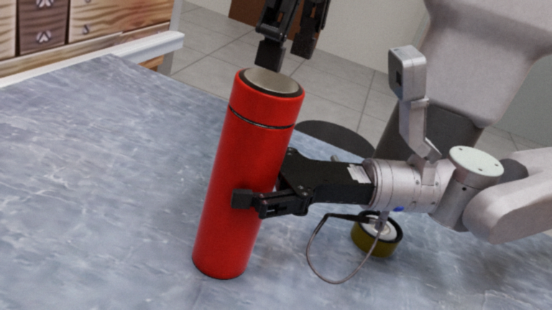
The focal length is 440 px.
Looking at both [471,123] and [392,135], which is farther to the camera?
[392,135]

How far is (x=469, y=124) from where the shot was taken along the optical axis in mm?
783

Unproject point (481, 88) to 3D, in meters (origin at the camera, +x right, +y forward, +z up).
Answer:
(0.349, 0.746, 0.113)

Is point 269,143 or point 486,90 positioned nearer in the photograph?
point 269,143

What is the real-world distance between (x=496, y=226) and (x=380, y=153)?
0.455 metres

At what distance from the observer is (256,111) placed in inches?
14.89

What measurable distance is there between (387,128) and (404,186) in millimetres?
441

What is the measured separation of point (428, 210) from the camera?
18.93 inches

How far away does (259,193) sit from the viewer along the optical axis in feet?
1.355

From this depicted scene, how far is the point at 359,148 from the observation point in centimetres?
152.0

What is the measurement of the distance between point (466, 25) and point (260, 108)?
1.600 feet

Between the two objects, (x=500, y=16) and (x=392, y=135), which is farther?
(x=392, y=135)

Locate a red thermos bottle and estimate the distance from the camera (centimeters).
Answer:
[243, 164], 40.5 centimeters

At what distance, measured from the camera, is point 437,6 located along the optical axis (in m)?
0.705

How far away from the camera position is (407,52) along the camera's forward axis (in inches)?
15.94

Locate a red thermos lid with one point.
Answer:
(276, 92)

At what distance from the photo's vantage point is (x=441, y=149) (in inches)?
31.77

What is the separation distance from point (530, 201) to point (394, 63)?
202mm

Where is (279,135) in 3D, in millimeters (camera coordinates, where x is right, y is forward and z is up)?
(4, 395, 18)
